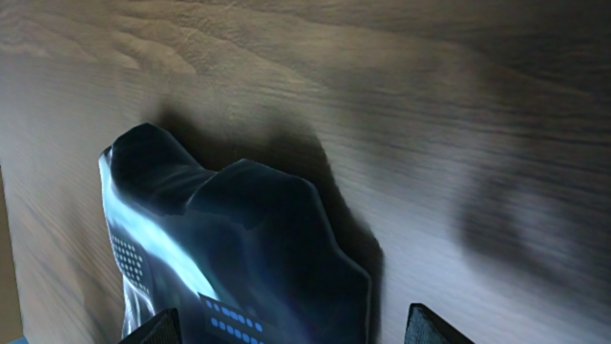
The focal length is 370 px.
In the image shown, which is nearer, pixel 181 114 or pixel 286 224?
pixel 286 224

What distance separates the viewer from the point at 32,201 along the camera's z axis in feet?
1.47

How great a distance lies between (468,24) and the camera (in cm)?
9.7

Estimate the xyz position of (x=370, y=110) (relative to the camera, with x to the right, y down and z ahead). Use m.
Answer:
(0.021, -0.020, 0.121)

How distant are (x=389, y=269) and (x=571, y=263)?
5.1 cm

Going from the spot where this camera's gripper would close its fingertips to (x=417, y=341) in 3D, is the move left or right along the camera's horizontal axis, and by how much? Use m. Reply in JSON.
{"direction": "right", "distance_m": 0.027}

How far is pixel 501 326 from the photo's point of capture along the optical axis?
103 millimetres

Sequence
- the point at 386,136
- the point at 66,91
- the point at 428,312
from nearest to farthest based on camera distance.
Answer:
1. the point at 428,312
2. the point at 386,136
3. the point at 66,91

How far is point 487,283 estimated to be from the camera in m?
0.10

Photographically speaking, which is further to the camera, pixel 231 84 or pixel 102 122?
pixel 102 122

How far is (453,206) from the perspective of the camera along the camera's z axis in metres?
0.11

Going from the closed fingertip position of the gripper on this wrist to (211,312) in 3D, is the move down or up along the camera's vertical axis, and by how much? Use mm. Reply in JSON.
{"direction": "down", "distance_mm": 19}

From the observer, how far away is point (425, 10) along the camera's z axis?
0.10 m

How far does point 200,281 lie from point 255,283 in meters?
0.03

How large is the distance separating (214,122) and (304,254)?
88 millimetres

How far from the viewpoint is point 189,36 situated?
18.3 cm

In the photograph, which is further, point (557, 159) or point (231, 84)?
point (231, 84)

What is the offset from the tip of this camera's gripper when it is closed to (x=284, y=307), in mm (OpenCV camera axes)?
(-4, 4, 26)

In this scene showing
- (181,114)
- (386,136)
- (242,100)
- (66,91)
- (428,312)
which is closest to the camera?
(428,312)

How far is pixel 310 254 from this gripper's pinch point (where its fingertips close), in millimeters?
33

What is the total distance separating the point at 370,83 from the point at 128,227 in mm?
130

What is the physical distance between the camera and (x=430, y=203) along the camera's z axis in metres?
0.11

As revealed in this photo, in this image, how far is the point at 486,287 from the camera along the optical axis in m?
0.10

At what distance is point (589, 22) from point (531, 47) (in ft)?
0.04

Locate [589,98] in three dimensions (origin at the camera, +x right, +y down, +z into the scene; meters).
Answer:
(0.063, -0.016, 0.083)

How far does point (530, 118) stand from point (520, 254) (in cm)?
3.5

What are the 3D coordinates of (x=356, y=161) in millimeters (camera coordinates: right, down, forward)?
(17, -3, 127)
